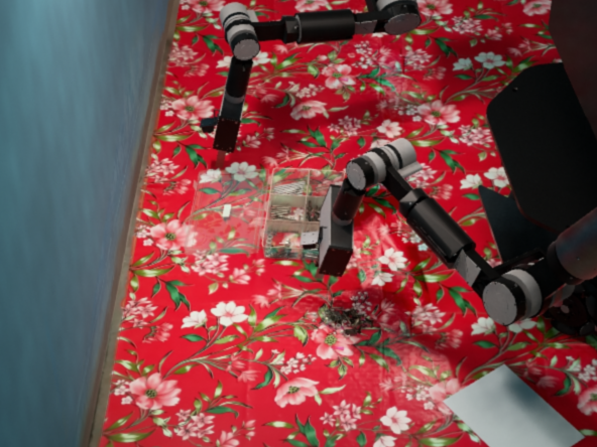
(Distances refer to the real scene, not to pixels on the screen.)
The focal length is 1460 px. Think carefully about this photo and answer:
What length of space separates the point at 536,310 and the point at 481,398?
29.9 centimetres

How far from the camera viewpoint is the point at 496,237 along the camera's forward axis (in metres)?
2.739

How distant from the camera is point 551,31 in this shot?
2.617m

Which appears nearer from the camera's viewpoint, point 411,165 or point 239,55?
point 411,165

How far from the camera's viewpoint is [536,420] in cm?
257.4

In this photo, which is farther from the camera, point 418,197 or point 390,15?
point 390,15

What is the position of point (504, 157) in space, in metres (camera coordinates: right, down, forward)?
(0.370, -0.118, 2.618)

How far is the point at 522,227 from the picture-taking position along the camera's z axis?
108.59 inches

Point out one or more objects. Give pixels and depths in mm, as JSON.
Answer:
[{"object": "white paper sheet", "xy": [524, 416], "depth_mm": 2580}, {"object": "clear compartment box", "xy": [211, 226], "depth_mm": 2934}]

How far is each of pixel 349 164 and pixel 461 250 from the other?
24.7 cm

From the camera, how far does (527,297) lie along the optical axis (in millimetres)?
2356

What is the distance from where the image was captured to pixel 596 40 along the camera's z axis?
236.1 cm

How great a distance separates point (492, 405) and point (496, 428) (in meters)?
0.052

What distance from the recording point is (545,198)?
2.538m

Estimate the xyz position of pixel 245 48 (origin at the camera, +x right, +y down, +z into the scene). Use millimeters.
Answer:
(-102, -336, 2805)

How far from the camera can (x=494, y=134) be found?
266.5 centimetres

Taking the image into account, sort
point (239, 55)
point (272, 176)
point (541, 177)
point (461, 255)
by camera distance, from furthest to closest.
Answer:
1. point (272, 176)
2. point (239, 55)
3. point (541, 177)
4. point (461, 255)

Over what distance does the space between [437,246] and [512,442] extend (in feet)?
1.293
